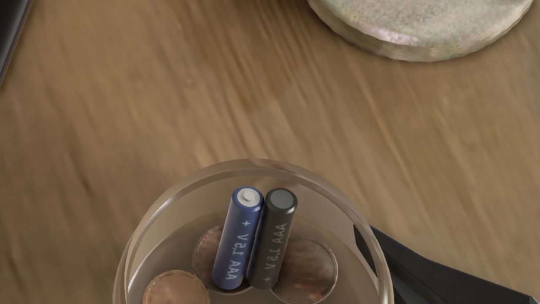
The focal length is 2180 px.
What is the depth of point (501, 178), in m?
0.730
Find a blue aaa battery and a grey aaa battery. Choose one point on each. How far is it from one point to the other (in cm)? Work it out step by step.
Blue aaa battery: at (234, 267), depth ≈ 69.5 cm
Grey aaa battery: at (268, 252), depth ≈ 68.7 cm
Offset across the image ≈ 1.2 cm
Depth offset = 69.5 - 68.7 = 0.8 cm
Straight-line distance = √(offset across the image² + depth offset²) = √(1.2² + 0.8²) = 1.4 cm
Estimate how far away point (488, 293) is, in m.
0.649
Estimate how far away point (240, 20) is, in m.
0.750
